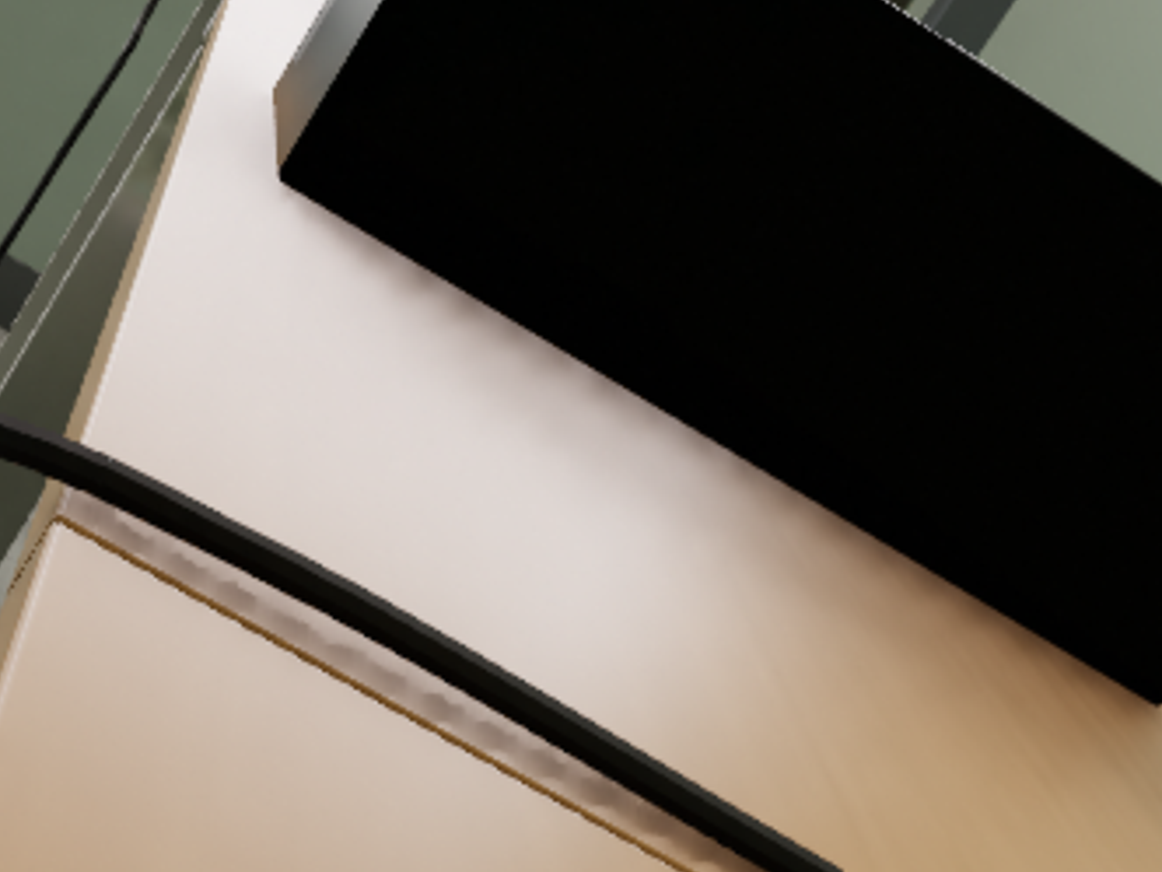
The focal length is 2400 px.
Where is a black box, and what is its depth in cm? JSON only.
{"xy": [635, 131], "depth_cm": 71.5}
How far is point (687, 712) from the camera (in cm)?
46.0
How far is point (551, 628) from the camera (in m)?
0.457
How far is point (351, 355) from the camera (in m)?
0.567
